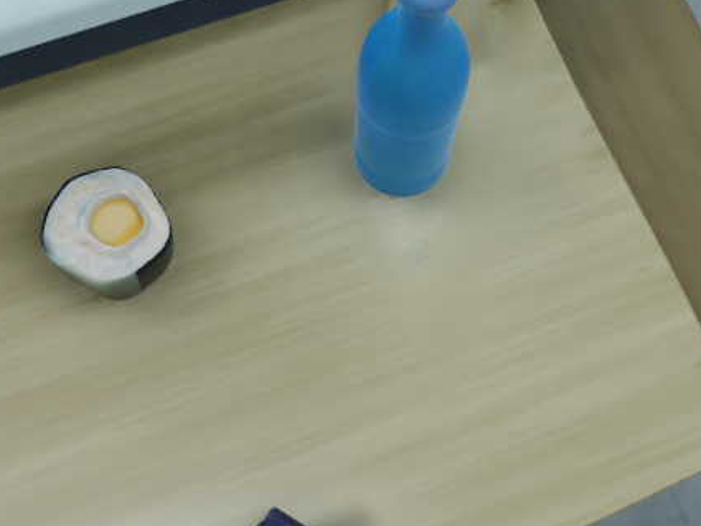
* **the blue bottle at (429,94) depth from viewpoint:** 34.6 centimetres
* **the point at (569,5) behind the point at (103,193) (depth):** 7.5 centimetres
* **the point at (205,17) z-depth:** 41.8 centimetres
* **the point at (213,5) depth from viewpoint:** 41.3 centimetres
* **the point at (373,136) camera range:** 37.6 centimetres
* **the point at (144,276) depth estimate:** 38.0 centimetres
